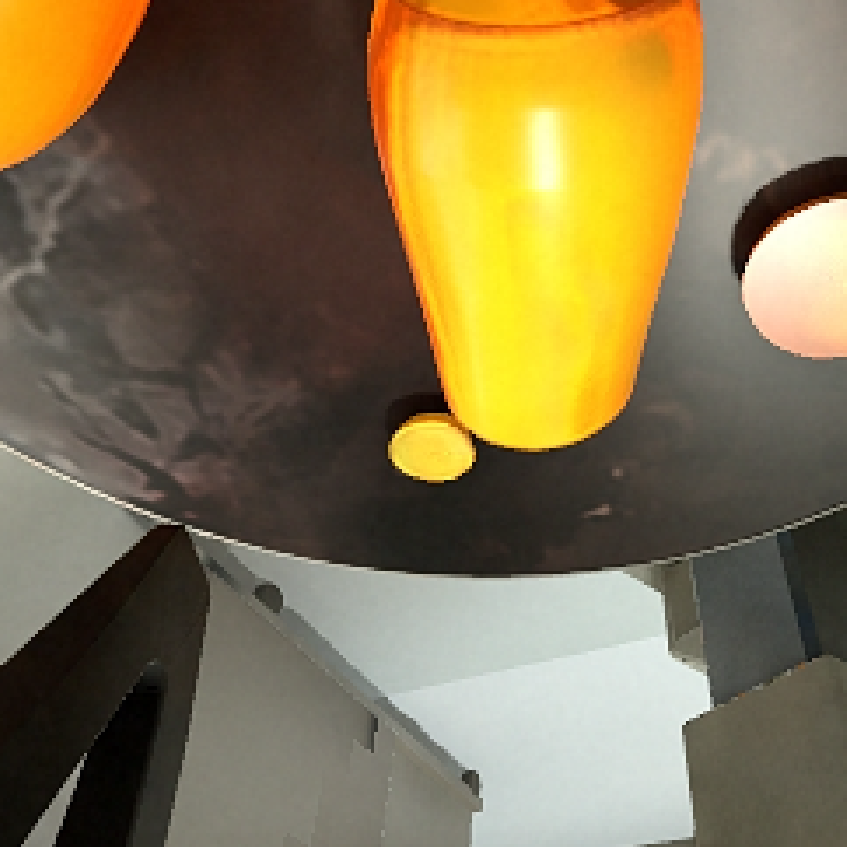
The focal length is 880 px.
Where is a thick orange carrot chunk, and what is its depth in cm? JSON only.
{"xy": [568, 197], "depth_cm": 13.9}
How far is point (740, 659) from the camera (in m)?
0.790
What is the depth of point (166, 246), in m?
0.209
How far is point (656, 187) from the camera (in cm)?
14.8
